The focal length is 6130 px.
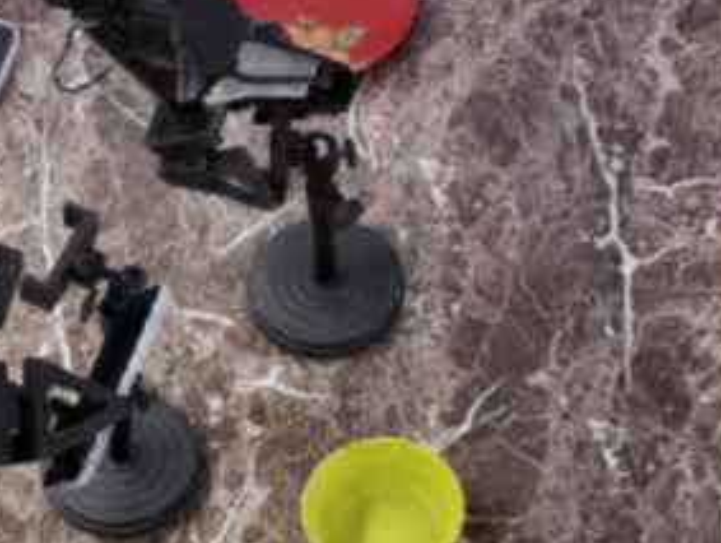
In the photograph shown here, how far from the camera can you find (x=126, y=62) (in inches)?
163.43

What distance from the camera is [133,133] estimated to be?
449.6 cm

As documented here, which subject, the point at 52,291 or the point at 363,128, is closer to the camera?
the point at 52,291

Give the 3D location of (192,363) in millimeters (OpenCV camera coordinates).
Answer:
(-120, 66, 4393)

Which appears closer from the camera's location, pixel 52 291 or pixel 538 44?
pixel 52 291

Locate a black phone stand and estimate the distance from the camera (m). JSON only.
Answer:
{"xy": [335, 296], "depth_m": 4.395}

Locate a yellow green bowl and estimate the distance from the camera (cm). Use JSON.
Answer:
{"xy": [391, 503], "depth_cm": 432.5}

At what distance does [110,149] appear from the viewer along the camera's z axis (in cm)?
449.0

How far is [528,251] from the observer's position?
14.553ft

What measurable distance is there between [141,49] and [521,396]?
445 mm

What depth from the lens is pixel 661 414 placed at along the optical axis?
4.36 meters

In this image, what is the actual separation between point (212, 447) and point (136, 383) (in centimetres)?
15.9

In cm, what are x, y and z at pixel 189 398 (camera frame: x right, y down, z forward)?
(-12.2, 9.1, 437.8)

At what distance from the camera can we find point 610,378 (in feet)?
14.37

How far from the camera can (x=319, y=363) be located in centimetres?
439.1

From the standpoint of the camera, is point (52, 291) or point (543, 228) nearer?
point (52, 291)

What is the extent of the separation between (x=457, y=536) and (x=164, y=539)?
8.45 inches

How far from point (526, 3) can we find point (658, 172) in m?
0.18

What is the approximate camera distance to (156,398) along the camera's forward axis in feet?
14.32
